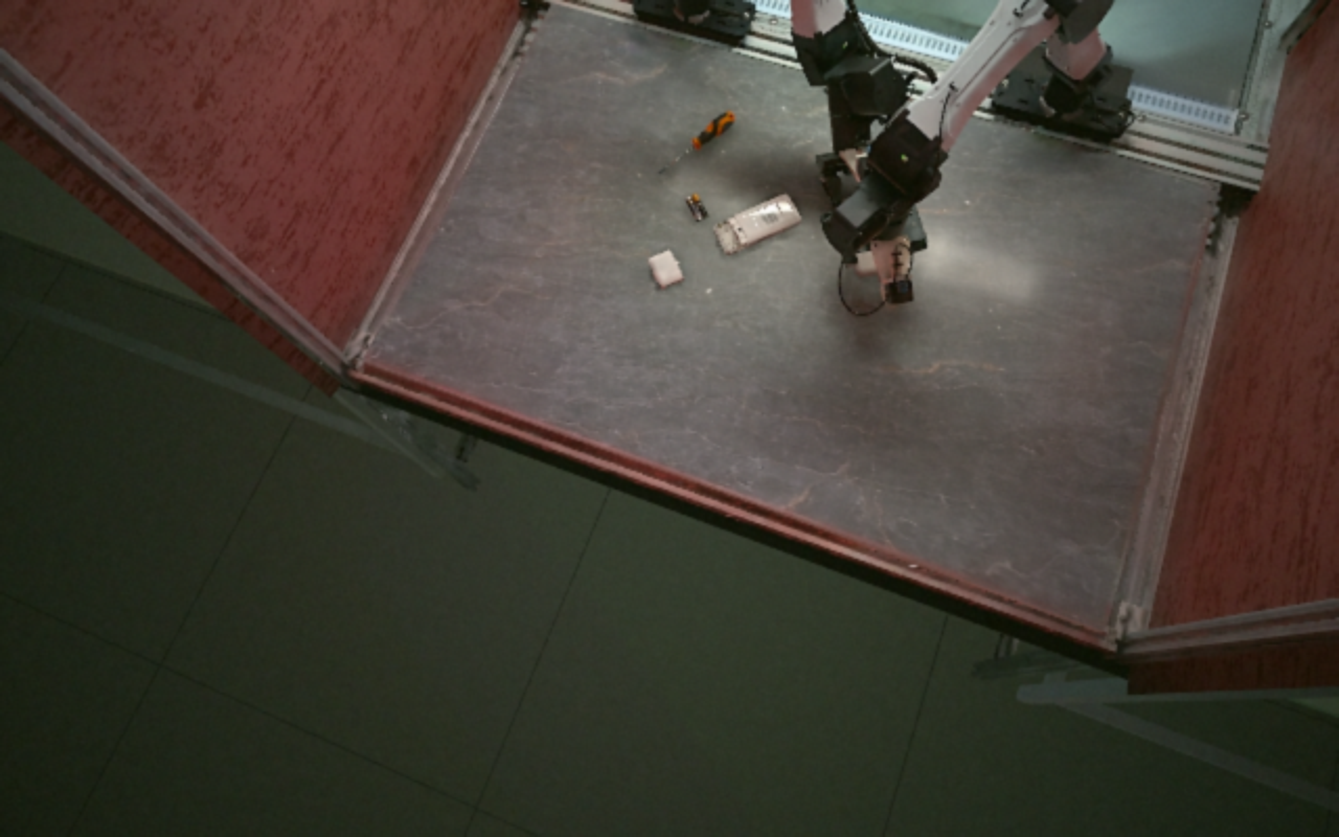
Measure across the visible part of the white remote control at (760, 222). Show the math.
True size ~ 12.5 cm
Edges: (720, 240), (794, 208)
Size in the image = sqrt((794 - 720)**2 + (240 - 208)**2) = 81 px
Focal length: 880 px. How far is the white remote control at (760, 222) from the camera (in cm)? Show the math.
Distance from the camera = focal length * true size / size in the image = 880 * 12.5 / 81 = 135.8 cm
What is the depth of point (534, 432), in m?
1.296
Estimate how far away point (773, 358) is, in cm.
128.4
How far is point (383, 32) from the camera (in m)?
1.211
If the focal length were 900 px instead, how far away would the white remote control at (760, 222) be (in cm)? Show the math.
Distance from the camera = focal length * true size / size in the image = 900 * 12.5 / 81 = 138.9 cm
